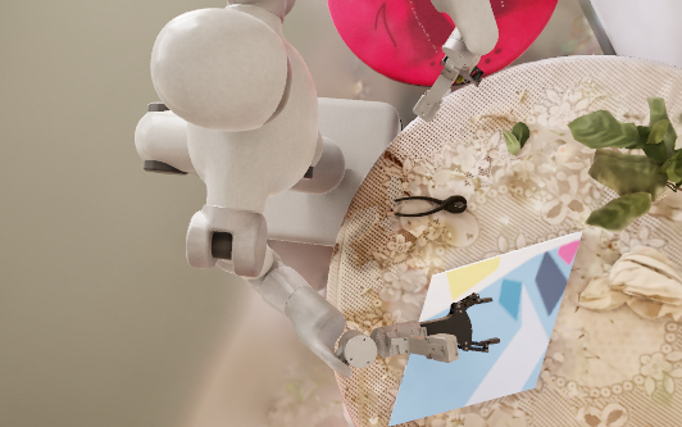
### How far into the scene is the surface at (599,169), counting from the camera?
1.19 m.

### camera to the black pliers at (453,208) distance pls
1.39 m.

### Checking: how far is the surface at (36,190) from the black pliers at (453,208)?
1.81 m.

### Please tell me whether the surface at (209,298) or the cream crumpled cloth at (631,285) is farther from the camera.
The surface at (209,298).

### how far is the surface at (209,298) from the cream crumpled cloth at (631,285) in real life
1.52 m.

